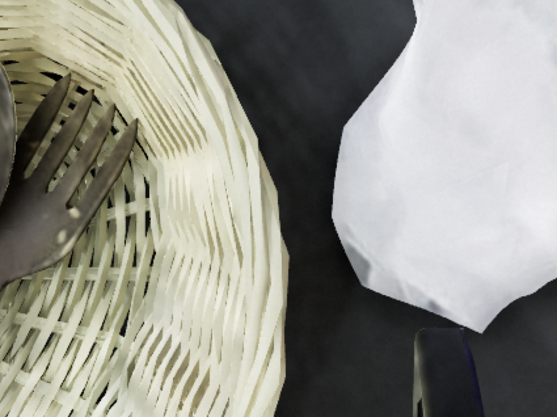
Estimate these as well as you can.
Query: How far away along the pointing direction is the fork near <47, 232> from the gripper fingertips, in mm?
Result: 95 mm in the pointing direction.
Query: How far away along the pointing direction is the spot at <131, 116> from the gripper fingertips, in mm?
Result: 96 mm in the pointing direction.
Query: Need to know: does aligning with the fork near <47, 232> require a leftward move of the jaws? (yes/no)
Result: Yes
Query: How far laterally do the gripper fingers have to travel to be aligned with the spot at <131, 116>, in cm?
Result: Should be 8 cm to the left.
